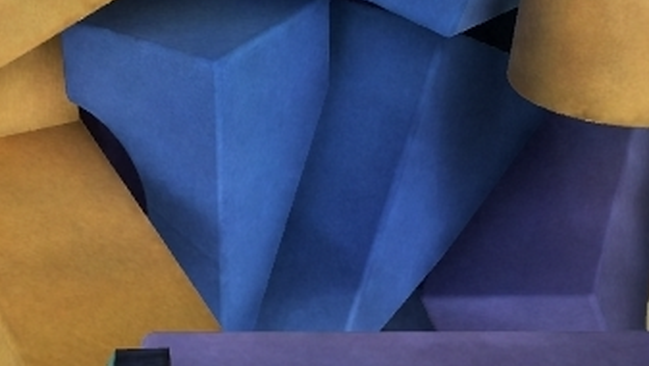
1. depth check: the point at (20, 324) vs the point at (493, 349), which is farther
point at (20, 324)
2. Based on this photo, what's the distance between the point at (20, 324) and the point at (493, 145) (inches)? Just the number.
4.7
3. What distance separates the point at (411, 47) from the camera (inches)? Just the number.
11.2
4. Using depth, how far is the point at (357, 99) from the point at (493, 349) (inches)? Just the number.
5.0
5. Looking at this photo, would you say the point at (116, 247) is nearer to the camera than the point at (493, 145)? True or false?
true
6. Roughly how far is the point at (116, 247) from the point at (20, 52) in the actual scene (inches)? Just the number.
1.5
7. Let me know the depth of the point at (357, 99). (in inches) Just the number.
11.4
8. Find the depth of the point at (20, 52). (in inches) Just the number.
10.1
